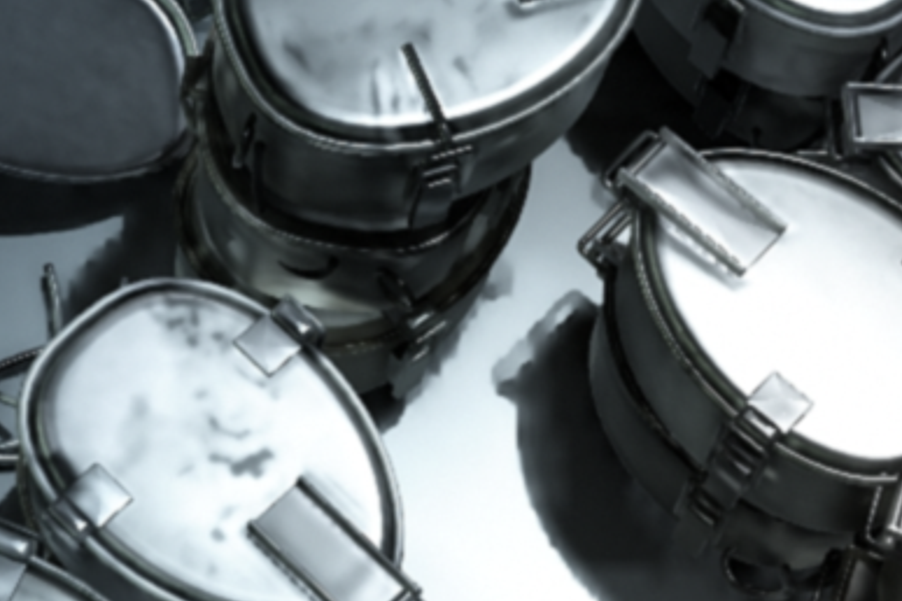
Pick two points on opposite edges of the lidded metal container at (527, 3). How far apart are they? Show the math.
True size ≈ 14.9 cm
Edges: (214, 21), (607, 63)
Size in the image = √((607 - 214)² + (63 - 21)²) = 395 px
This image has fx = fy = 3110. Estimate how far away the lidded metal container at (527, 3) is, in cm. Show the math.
Depth = focal length × true size / size in the image = 3110 × 14.9 / 395 = 117.3 cm
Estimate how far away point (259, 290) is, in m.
1.26
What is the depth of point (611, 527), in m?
1.32
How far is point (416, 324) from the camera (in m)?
1.26
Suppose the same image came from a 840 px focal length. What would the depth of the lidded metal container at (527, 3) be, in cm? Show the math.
Depth = focal length × true size / size in the image = 840 × 14.9 / 395 = 31.7 cm
